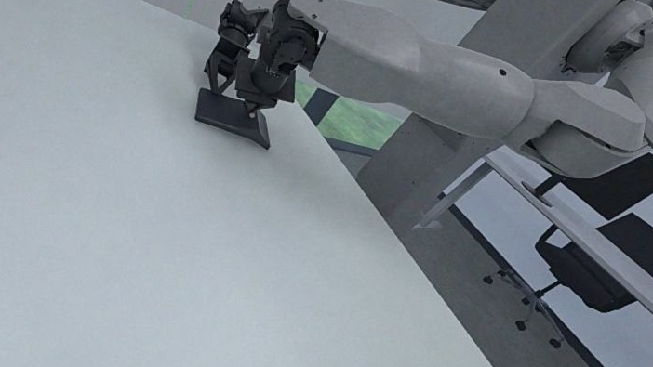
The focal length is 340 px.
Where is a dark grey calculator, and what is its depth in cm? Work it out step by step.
Pixel: (222, 117)
Edge pixels: (197, 101), (267, 130)
Apparent size = sqrt((267 - 197)^2 + (130 - 101)^2) = 76 px
Real size ≈ 15.0 cm
Distance from the camera = focal length * real size / apparent size = 340 * 15.0 / 76 = 67.1 cm
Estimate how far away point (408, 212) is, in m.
1.057
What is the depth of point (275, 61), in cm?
46.0
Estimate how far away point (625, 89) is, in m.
0.522
